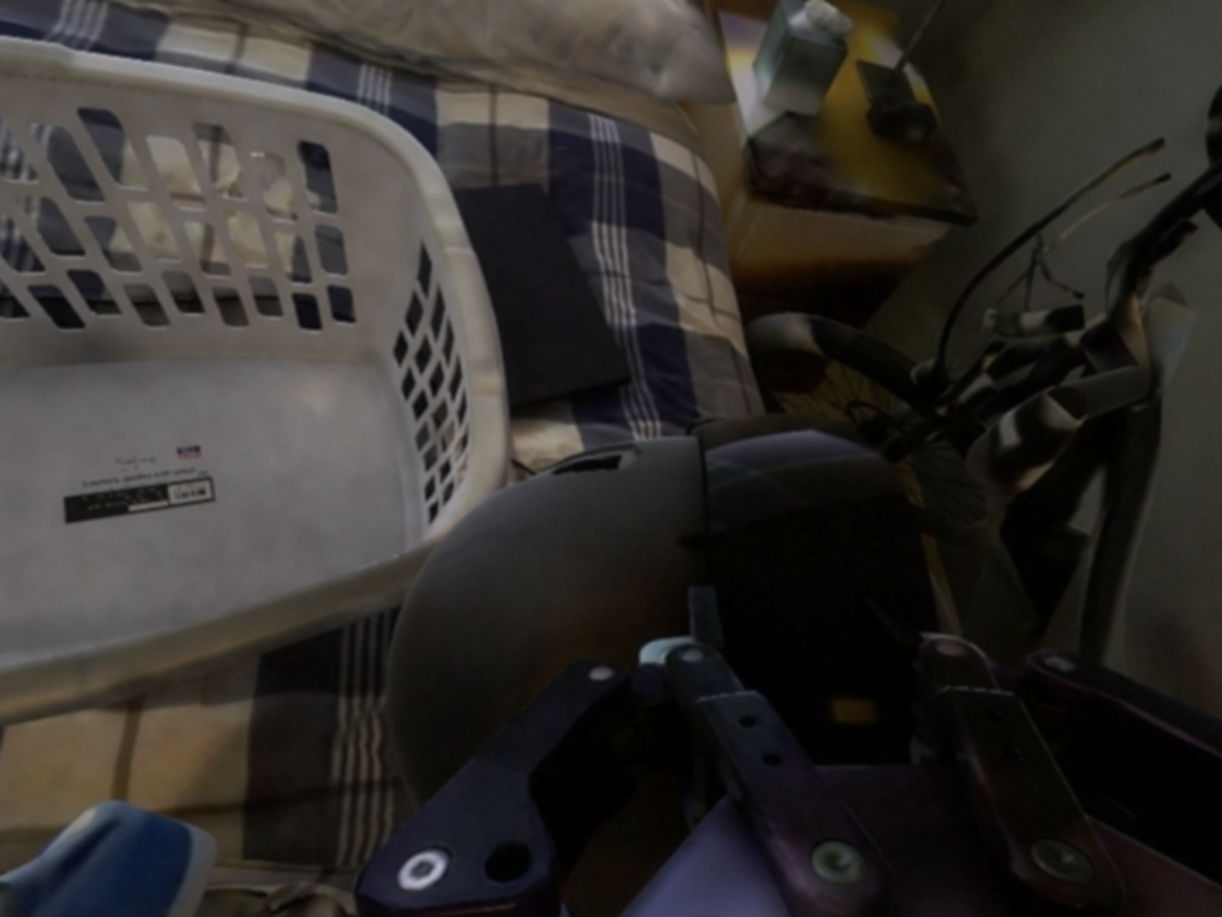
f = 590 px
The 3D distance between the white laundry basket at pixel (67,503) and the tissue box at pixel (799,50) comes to 1155 millimetres.
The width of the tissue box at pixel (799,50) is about 146 millimetres.
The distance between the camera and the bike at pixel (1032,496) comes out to 819 millimetres.
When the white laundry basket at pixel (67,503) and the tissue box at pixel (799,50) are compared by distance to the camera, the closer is the white laundry basket.
